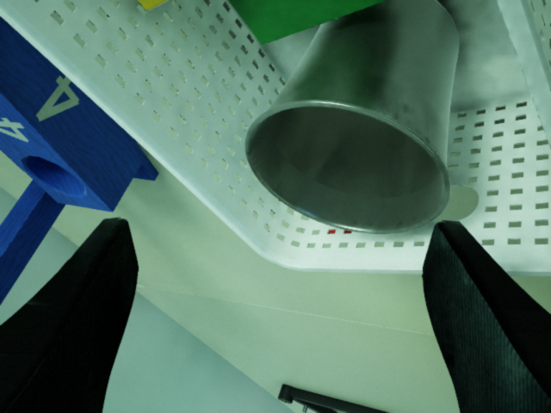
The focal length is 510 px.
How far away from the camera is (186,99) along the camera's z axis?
22.0cm

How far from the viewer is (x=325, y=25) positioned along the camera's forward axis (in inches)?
8.08

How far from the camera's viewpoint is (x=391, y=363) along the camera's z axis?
2.063 feet

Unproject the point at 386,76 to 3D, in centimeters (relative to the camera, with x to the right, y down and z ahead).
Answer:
(3.7, -4.3, 17.1)

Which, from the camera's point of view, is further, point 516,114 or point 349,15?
point 516,114

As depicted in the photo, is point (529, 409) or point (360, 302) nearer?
point (529, 409)

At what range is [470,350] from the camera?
0.118 metres

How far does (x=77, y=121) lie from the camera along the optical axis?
0.334 meters

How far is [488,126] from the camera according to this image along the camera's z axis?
232mm

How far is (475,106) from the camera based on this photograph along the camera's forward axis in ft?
0.794

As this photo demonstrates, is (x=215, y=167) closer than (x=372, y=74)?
No

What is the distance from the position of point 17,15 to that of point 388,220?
0.155m

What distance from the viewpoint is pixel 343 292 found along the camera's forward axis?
0.497 meters

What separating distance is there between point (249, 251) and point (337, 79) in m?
0.335

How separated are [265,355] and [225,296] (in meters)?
0.230

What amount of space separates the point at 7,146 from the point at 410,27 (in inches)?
10.86

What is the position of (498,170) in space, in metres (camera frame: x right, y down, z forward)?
(0.094, -0.015, 0.216)
